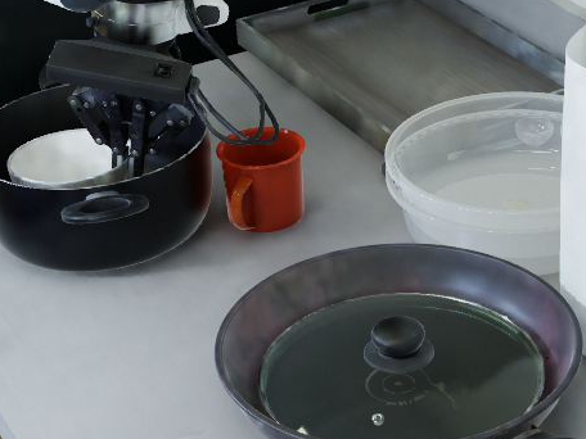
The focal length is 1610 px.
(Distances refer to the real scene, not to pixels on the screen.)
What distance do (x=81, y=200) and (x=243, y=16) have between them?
634mm

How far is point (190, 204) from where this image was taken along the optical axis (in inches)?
63.55

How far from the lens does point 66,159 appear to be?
172.0cm

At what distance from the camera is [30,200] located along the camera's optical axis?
61.33 inches

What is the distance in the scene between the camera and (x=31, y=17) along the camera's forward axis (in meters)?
1.980

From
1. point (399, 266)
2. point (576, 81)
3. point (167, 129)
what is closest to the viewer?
point (576, 81)

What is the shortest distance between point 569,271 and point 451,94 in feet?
1.726

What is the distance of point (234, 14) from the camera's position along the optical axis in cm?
210.7

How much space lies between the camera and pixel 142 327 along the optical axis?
1.517 metres

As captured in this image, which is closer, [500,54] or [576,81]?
[576,81]

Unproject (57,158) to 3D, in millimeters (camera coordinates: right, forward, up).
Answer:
(-250, 1716, 65)

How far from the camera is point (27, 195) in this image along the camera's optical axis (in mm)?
1556

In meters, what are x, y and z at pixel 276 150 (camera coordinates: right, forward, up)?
(-0.017, 1.691, 0.072)

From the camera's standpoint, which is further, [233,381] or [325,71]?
[325,71]

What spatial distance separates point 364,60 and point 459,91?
0.492 ft

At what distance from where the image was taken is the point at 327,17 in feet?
6.944

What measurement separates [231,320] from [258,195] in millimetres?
242

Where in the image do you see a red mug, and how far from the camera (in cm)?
(278,166), 161.1 cm
